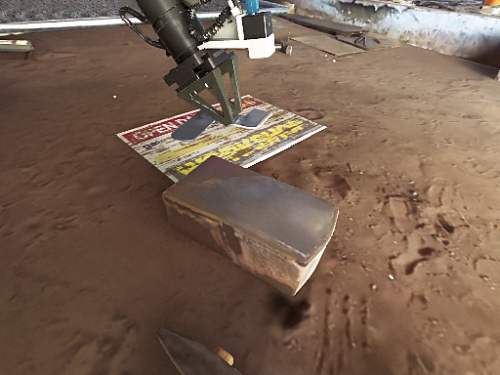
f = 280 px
Planning a pinch grasp on the metal block at 276,227: how wide is it?
A. 4.2 centimetres B. 14.2 centimetres C. 7.8 centimetres D. 26.0 centimetres
B. 14.2 centimetres
Need to know how long the metal block at 276,227 is before moving on.
A. 23.3 centimetres B. 34.9 centimetres
A. 23.3 centimetres
So how far away from us is the wooden handled hammer at 182,352 in this picture?
A. 9.7 centimetres B. 17.0 centimetres C. 5.6 centimetres D. 29.6 centimetres
D. 29.6 centimetres
How far away from the viewer does the metal block at 276,227 sit?
A. 37.4 centimetres B. 21.2 centimetres C. 12.0 centimetres
A. 37.4 centimetres
